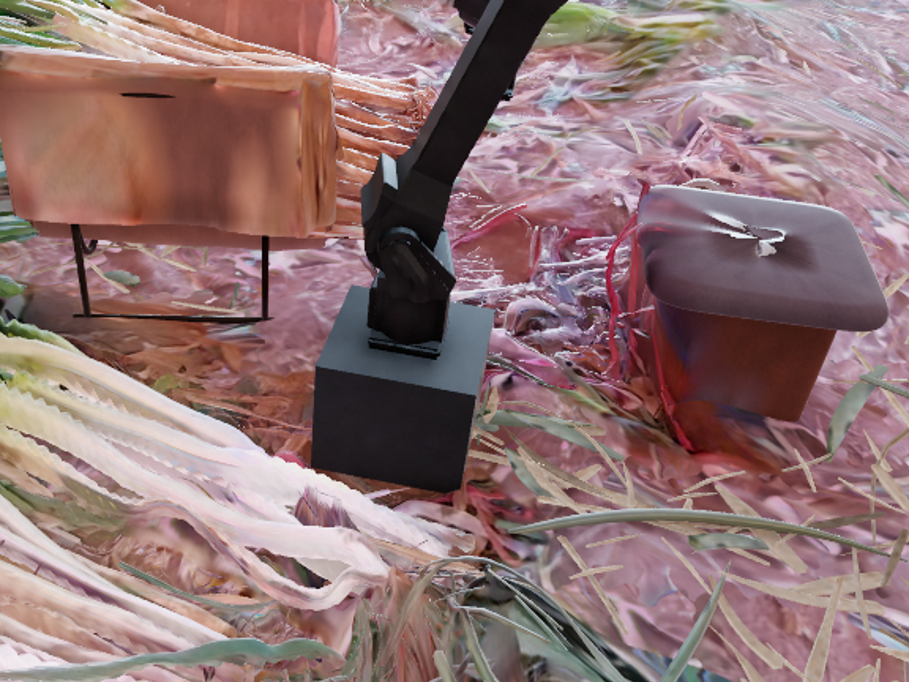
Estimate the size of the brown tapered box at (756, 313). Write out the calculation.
True span ≈ 23.3 cm
Endpoints: (743, 410), (772, 198)
Apparent span = sqrt((772 - 743)^2 + (410 - 198)^2) = 214 px
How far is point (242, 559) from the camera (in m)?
0.838
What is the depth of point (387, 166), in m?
0.838
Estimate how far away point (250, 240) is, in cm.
112.5
